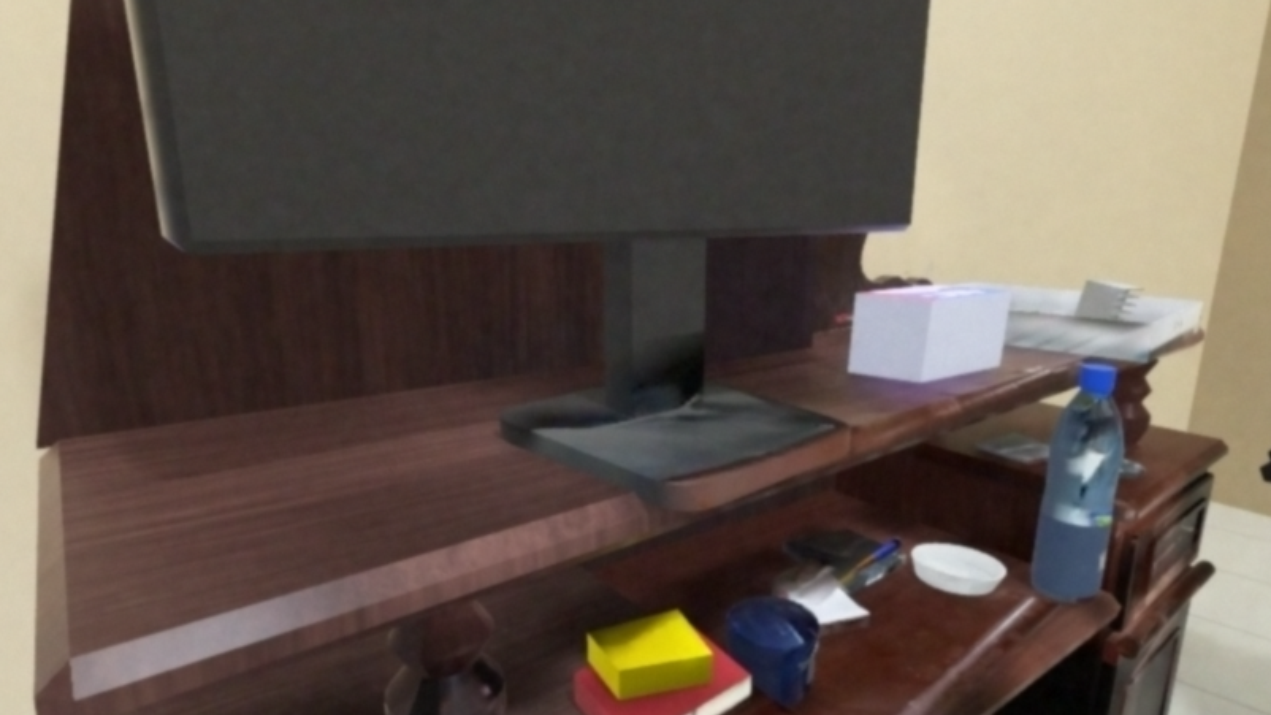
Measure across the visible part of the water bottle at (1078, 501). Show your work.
True size ≈ 21.5 cm
Opposite edges: (1063, 602), (1095, 392)
Apparent size = √((1095 − 1063)² + (602 − 392)²) = 212 px
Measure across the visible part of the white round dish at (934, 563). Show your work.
True size ≈ 8.8 cm
Opposite edges: (913, 558), (999, 580)
Apparent size = √((999 − 913)² + (580 − 558)²) = 89 px
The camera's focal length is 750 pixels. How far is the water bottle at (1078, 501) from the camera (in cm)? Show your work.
Distance from the camera = focal length × true size / apparent size = 750 × 21.5 / 212 = 76.1 cm
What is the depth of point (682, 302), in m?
0.49
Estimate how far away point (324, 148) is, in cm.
32.8
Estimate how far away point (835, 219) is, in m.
0.56
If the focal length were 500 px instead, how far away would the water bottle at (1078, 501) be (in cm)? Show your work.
Distance from the camera = focal length × true size / apparent size = 500 × 21.5 / 212 = 50.7 cm
